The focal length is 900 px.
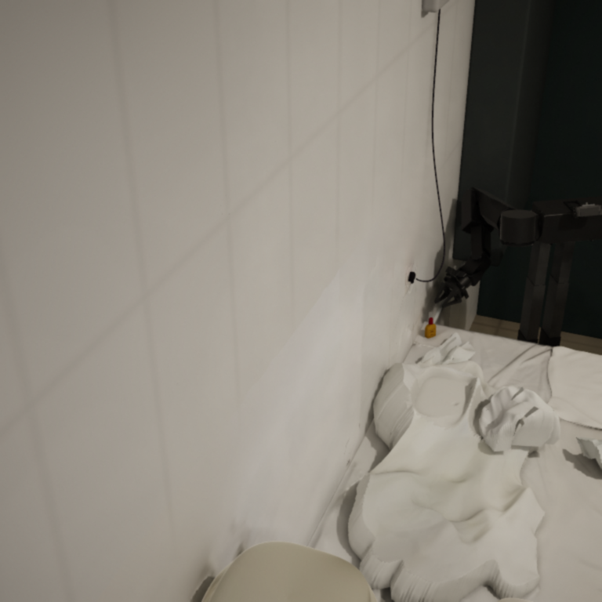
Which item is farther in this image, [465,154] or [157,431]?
[465,154]

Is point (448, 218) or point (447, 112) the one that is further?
point (448, 218)

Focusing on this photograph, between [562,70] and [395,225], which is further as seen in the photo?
[562,70]

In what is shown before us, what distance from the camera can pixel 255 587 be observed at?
170.0 centimetres

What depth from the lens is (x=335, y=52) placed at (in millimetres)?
1971

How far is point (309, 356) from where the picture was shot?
2.202 metres

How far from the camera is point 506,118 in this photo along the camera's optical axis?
339.6 centimetres

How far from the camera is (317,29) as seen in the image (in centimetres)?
183.9

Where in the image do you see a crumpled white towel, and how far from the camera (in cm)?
(545, 421), 263.8 cm

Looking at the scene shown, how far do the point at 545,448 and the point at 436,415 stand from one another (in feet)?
1.237

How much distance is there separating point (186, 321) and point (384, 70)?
1113mm

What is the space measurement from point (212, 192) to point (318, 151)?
52.0 centimetres

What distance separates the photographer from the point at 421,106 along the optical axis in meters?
2.792

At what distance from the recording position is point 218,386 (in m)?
1.707

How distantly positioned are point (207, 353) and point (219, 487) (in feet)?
1.091

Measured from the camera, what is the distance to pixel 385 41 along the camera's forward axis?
230.2 cm

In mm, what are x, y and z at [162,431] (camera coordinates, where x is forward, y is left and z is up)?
(1520, 234, -221)

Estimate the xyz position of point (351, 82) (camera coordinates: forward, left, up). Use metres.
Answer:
(2.110, -0.119, 0.512)
